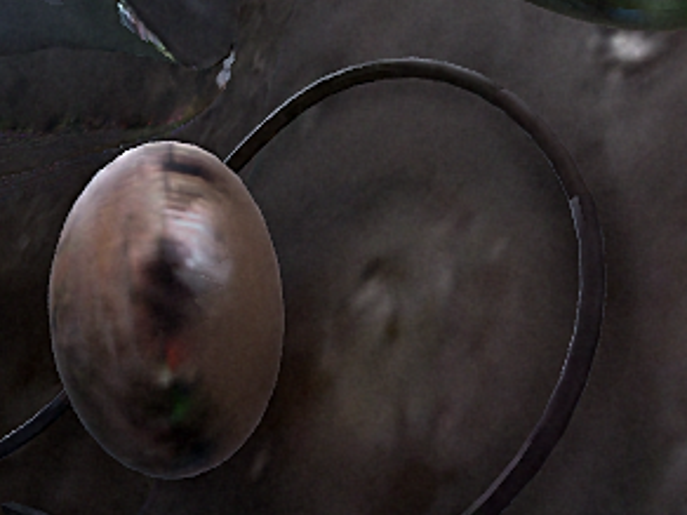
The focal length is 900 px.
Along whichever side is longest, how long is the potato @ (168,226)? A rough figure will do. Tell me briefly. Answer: Roughly 7cm at its longest.
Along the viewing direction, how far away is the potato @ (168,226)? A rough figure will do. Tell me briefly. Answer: Approximately 19cm.
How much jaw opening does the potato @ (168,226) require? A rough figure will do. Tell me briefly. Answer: Something like 5cm.
